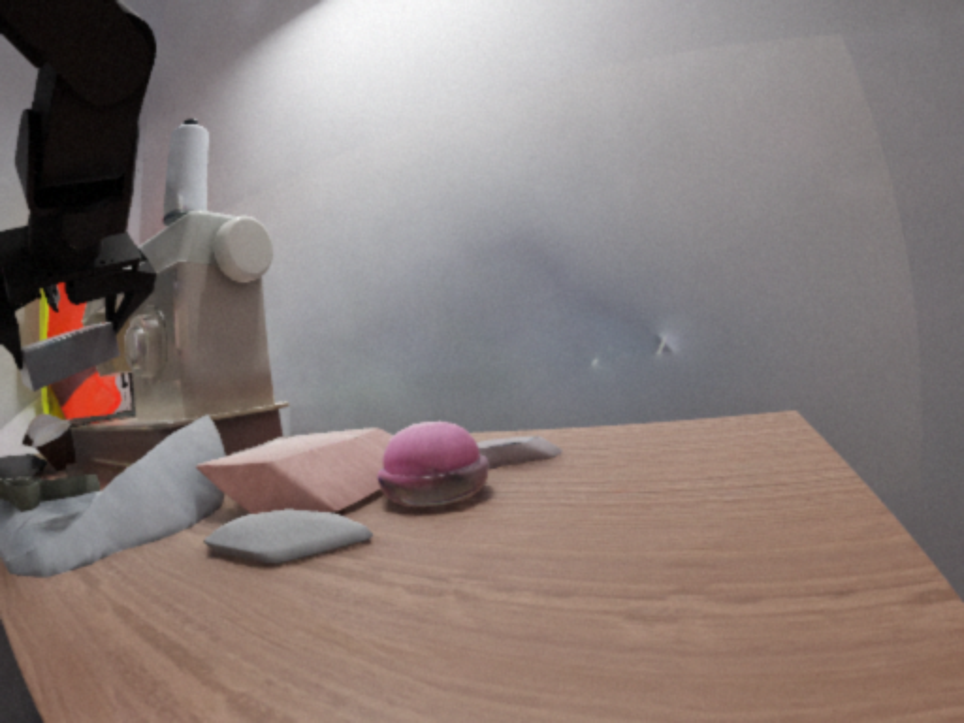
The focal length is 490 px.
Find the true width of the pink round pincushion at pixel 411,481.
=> The pink round pincushion at pixel 411,481 is approximately 6.2 centimetres in width.
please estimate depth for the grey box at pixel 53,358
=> The range from the camera to the grey box at pixel 53,358 is 26.5 centimetres.
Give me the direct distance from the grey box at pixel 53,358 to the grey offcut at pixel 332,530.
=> Between the grey box at pixel 53,358 and the grey offcut at pixel 332,530, the distance is 25.8 centimetres.
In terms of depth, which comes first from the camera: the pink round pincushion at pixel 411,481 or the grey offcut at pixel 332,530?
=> Between the pink round pincushion at pixel 411,481 and the grey offcut at pixel 332,530, the one closer to the camera is the grey offcut.
